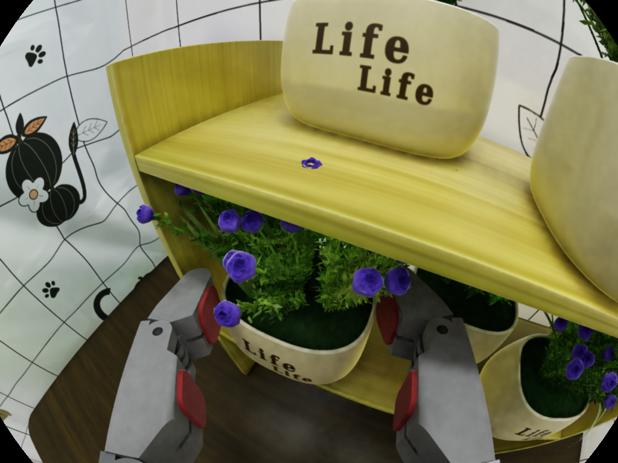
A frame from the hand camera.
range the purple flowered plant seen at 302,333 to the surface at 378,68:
14.5 centimeters
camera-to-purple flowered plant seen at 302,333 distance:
14.5 centimeters
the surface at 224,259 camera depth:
8.3 centimeters
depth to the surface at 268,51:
15.3 centimeters
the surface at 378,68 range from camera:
7.6 centimeters
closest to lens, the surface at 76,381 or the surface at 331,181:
the surface at 331,181
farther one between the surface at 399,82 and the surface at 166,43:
the surface at 166,43
